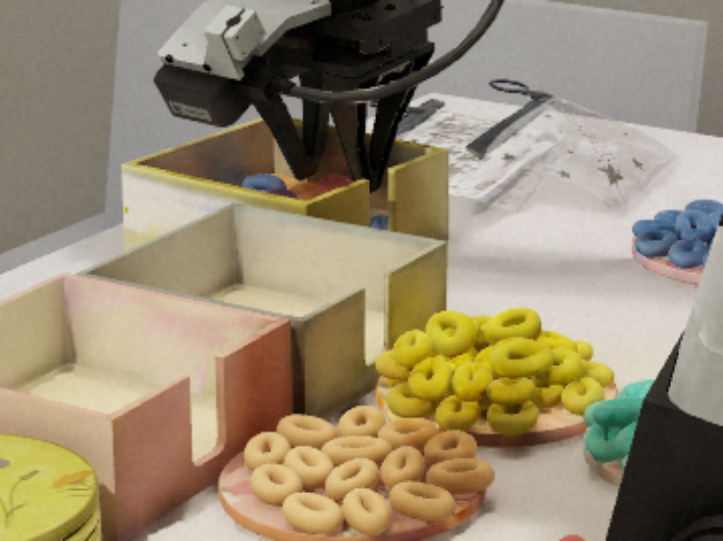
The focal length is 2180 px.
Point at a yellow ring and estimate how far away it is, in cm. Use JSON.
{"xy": [509, 426], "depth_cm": 86.4}
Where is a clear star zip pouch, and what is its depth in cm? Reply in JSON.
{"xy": [540, 126], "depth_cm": 121.6}
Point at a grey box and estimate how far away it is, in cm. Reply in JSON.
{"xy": [356, 297], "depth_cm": 90.5}
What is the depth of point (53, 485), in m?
0.746
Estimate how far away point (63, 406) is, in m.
0.783
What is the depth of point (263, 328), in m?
0.873
